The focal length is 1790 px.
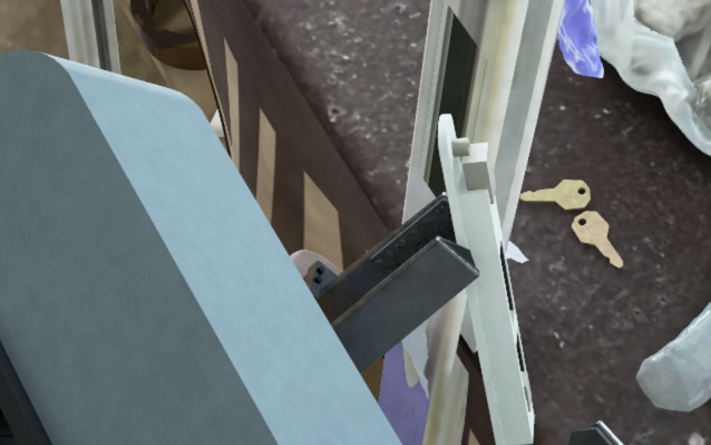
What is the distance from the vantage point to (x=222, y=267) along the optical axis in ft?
1.100

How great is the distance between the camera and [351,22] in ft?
3.887

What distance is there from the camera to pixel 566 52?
2.806ft

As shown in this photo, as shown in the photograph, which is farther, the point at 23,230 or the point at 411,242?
the point at 411,242

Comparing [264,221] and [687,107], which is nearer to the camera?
[264,221]

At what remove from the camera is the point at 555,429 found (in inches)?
41.19

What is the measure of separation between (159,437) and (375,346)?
491 mm

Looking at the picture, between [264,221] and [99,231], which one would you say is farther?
[264,221]

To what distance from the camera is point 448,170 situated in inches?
30.10

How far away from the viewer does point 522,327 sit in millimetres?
1077

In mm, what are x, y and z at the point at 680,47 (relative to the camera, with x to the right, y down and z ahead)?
(208, -112, 1140)

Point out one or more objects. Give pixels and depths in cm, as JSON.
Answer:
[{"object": "white window lock", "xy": [481, 216], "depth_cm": 77.9}, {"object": "long translucent package", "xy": [698, 376], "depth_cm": 103.7}]

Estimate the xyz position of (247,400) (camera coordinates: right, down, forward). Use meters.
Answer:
(-0.019, 0.031, 0.311)

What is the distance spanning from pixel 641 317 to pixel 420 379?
0.143 m

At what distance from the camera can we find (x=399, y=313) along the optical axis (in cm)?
79.8

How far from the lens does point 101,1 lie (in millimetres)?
1620

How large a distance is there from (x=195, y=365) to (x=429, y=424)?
0.838 m
